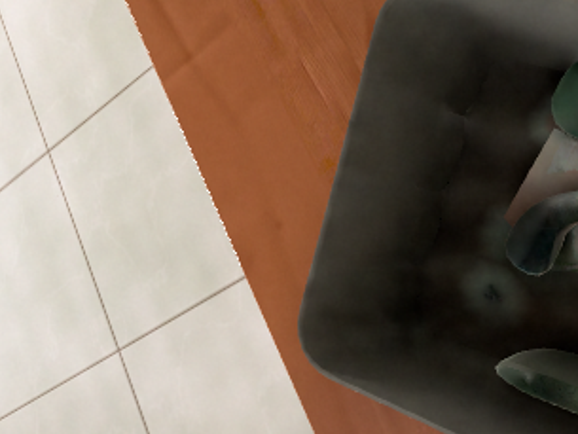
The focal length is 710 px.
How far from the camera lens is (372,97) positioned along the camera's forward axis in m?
0.239

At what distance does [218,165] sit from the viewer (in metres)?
0.350

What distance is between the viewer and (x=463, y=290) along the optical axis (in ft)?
0.887

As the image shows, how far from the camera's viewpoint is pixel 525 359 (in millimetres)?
222

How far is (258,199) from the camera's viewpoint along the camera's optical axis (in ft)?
1.102

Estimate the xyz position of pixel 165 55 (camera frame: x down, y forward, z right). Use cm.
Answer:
(-8.0, 37.0, -6.0)

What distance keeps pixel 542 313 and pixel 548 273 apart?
1.5cm

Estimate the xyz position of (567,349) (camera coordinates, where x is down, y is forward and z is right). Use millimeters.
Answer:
(49, 251, 103)

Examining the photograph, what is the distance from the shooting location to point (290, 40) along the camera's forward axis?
327mm

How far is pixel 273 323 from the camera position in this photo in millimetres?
330

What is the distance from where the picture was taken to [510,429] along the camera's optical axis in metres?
0.221

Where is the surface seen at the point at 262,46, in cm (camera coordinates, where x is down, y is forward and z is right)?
(-7.8, 33.6, -1.1)

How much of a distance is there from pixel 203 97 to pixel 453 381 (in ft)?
0.613

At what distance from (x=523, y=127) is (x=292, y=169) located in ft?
0.360

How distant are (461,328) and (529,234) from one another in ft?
0.181

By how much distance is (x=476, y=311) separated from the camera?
27.1cm
